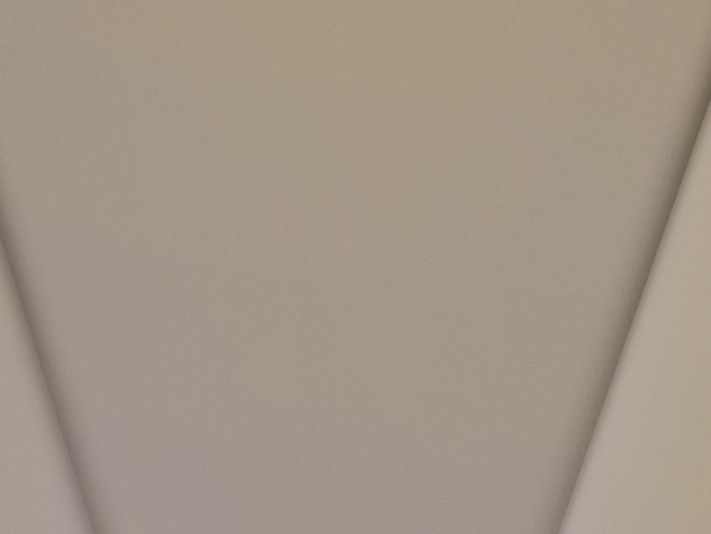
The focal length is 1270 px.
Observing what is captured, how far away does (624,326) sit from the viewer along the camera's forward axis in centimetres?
7.0

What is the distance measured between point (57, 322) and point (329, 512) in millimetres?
27

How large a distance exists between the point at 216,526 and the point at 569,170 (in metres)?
0.052

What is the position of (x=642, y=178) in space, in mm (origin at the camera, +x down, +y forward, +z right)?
(-4, 61, 14)

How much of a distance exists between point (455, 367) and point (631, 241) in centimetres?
1.6

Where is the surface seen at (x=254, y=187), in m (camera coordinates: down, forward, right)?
(-0.004, 0.067, -0.005)

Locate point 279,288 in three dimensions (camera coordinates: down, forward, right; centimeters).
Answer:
(0.1, 7.4, -0.4)

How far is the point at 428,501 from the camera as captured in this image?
0.298 feet

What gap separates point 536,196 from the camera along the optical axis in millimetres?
63

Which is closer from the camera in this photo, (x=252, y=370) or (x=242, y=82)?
(x=242, y=82)

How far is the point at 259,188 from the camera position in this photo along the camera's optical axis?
0.219 feet

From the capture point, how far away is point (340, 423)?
8.5 cm

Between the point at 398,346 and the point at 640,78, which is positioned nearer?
the point at 640,78

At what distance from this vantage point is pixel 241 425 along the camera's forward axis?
0.087m

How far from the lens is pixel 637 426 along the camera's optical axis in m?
0.061

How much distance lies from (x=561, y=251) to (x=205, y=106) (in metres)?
0.020

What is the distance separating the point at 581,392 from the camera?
3.00 inches

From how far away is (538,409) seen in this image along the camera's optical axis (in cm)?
7.8

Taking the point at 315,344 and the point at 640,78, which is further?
the point at 315,344
